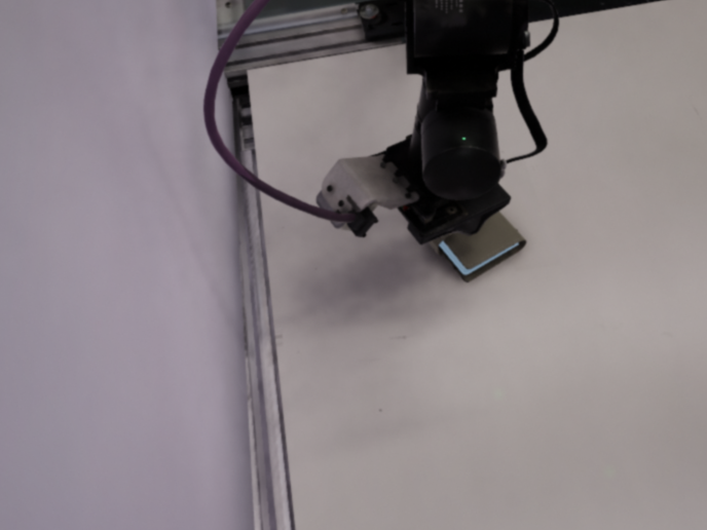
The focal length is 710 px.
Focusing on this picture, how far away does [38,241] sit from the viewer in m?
0.285

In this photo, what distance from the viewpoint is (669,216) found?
0.765 meters

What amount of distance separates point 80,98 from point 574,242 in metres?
0.548

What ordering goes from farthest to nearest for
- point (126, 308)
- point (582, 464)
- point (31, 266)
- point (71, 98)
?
1. point (582, 464)
2. point (126, 308)
3. point (71, 98)
4. point (31, 266)

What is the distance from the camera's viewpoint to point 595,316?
2.331 feet

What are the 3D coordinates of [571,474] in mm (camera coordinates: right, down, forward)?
(194, 185, 634)

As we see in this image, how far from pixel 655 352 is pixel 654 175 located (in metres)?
0.218

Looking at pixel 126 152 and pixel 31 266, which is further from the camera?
pixel 126 152

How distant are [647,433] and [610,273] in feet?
0.552

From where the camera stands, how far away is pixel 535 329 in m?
0.708

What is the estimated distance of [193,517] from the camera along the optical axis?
0.461m

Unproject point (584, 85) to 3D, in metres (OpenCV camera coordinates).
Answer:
(0.281, -0.218, 0.870)

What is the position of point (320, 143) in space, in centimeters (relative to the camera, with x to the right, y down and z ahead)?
(-4.0, -14.6, 85.3)

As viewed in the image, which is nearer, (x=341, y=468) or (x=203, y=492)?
(x=203, y=492)

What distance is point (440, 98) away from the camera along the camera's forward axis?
515 mm

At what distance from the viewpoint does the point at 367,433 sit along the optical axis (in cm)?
66.5

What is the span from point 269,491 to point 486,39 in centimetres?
46.1

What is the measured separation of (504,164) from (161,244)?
0.248m

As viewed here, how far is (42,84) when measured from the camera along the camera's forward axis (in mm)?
313

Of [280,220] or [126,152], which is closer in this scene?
[126,152]

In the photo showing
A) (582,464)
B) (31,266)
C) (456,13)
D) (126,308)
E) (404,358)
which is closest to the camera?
(31,266)

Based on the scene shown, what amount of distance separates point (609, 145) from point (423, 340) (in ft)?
1.076

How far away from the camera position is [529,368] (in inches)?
27.06
